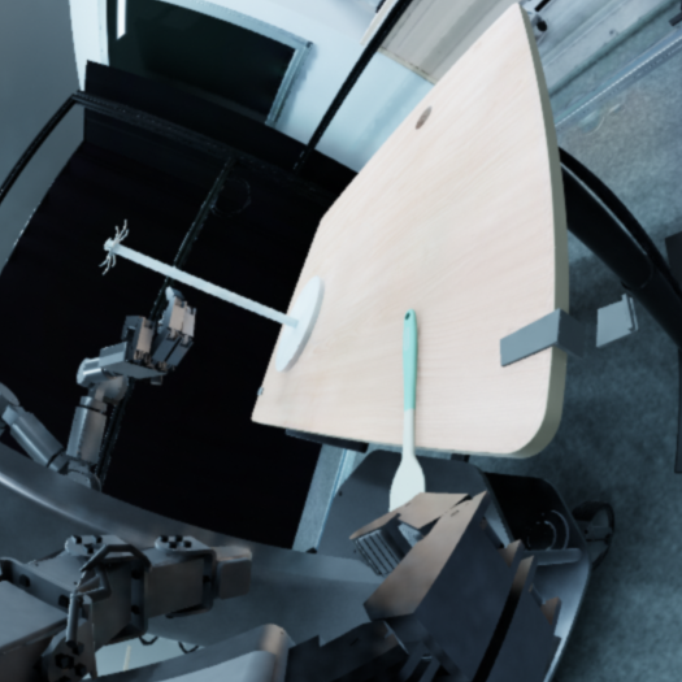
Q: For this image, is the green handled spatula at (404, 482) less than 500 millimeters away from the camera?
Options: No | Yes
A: Yes
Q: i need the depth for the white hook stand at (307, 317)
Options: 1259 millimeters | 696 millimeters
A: 696 millimeters
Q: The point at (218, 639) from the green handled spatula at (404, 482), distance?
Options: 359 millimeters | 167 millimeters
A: 359 millimeters
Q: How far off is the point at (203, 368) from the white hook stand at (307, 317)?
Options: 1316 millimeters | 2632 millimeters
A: 1316 millimeters
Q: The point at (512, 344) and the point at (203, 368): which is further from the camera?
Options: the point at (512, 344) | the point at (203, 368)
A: the point at (203, 368)
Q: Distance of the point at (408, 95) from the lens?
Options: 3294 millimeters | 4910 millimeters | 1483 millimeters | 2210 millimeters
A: 1483 millimeters
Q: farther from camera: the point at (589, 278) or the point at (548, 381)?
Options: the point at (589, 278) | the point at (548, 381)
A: the point at (589, 278)
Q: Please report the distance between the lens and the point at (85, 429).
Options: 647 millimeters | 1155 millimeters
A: 647 millimeters
